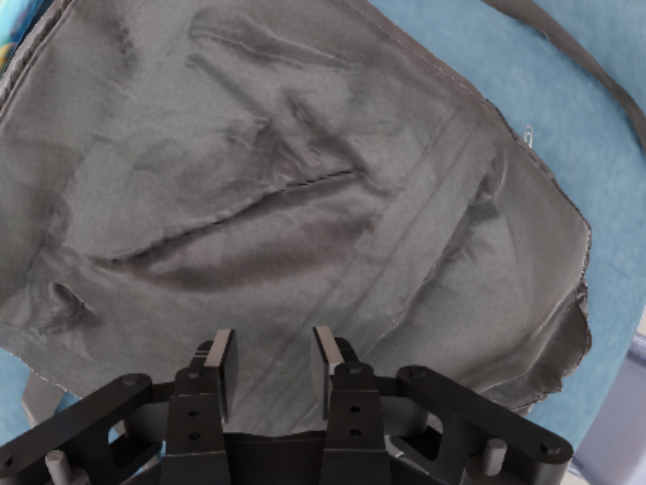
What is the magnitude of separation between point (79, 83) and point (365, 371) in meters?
0.193

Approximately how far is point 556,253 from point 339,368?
18.3 cm

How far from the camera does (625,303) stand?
11.74 inches

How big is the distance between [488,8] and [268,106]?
0.639ft

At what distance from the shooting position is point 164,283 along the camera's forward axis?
0.184m

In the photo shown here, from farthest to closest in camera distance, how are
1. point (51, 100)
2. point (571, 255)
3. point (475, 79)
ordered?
point (475, 79) → point (571, 255) → point (51, 100)

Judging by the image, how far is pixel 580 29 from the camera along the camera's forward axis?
0.828 ft

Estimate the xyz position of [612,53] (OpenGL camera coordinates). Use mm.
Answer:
(270, 169, -260)

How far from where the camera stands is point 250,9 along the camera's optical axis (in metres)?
0.173

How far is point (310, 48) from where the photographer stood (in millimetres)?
178

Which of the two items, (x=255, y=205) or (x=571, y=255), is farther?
(x=571, y=255)

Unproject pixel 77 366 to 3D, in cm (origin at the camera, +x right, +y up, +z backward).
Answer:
(-14.2, -7.4, -18.8)

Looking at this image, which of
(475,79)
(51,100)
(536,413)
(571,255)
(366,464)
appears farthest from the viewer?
(536,413)

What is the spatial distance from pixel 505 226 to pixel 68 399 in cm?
33.2

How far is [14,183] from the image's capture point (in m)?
0.156

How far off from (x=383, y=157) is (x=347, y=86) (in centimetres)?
4.0

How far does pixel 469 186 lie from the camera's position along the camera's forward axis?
0.201 meters

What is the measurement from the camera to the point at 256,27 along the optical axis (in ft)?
0.572

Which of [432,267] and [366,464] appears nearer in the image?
[366,464]

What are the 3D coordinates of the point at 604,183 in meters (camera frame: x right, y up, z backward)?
(0.245, 0.051, -0.274)

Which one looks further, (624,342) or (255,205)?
(624,342)

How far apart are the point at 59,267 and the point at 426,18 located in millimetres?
283

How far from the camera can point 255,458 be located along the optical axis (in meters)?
0.072
